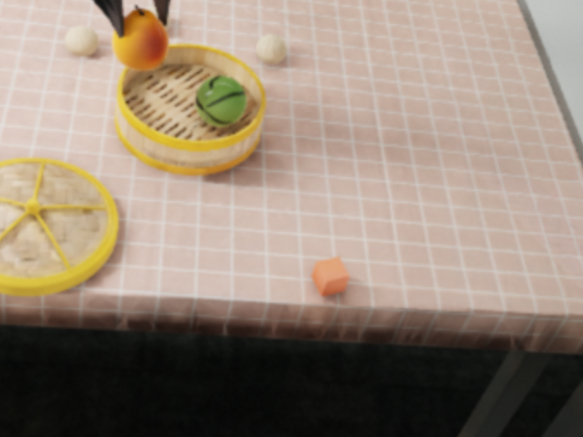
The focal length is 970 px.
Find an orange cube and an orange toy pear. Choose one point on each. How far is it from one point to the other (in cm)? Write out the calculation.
Orange cube: at (327, 272), depth ~ 128.6 cm
Orange toy pear: at (148, 35), depth ~ 133.1 cm
Gap across the image ~ 40.1 cm
Depth gap = 133.1 - 128.6 = 4.5 cm
Straight-line distance = sqrt(gap across the image**2 + depth gap**2) = sqrt(40.1**2 + 4.5**2) = 40.4 cm
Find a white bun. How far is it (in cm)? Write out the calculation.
Pixel: (79, 35)
Opposite edges: (65, 41), (99, 41)
Size in pixels = 99 - 65 = 34 px
Physical size ~ 5.2 cm
Depth = focal length * physical size / size in pixels = 970 * 5.2 / 34 = 148.4 cm
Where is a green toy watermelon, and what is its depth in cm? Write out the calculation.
Pixel: (210, 100)
Opposite edges: (194, 101), (245, 101)
Size in pixels = 245 - 194 = 51 px
Physical size ~ 7.4 cm
Depth = focal length * physical size / size in pixels = 970 * 7.4 / 51 = 140.7 cm
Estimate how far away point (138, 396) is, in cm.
196.0
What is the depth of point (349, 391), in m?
2.072
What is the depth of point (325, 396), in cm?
205.1
